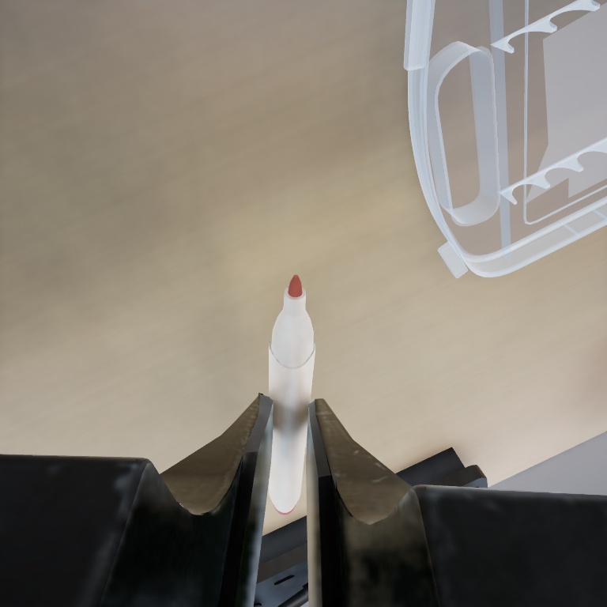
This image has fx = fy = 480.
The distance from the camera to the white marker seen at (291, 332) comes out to 0.115m.
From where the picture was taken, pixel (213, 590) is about 0.065m away.
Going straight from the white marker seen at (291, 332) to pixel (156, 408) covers 0.127m.
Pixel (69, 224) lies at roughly 0.150m from the camera.
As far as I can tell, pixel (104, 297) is 0.171m from the camera.
